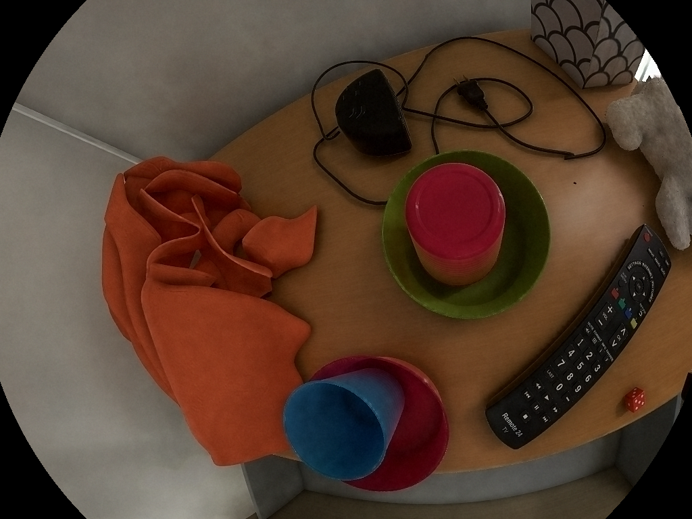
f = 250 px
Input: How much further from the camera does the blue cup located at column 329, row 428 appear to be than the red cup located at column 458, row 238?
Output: Roughly 5.3 cm.
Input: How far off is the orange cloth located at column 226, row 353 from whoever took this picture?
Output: Roughly 19.0 cm.
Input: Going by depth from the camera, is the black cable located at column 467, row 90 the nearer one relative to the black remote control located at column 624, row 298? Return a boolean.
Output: False
